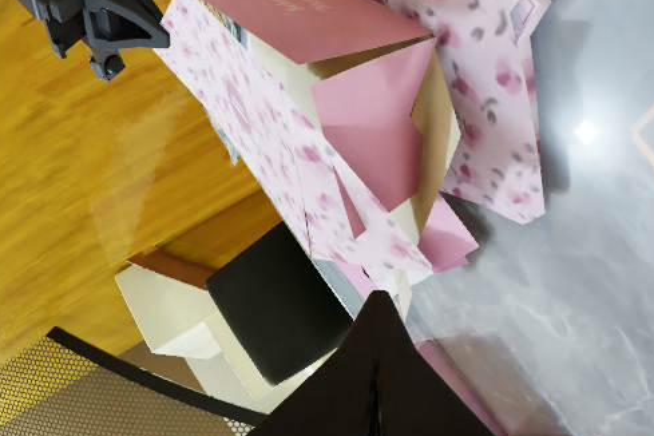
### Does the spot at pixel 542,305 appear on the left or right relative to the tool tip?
Hmm, right.

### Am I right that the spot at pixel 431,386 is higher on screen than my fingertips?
No.

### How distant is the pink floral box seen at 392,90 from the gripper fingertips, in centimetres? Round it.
Around 8 centimetres, I'd say.

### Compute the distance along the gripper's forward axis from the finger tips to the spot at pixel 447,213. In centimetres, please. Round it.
11 centimetres forward.

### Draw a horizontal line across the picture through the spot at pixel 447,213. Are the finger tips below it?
Yes.

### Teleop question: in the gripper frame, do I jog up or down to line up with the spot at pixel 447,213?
Move down.

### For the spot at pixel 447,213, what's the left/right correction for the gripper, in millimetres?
About 38 millimetres to the right, I think.

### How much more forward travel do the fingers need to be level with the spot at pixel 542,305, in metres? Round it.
The spot at pixel 542,305 is 0.07 metres ahead.

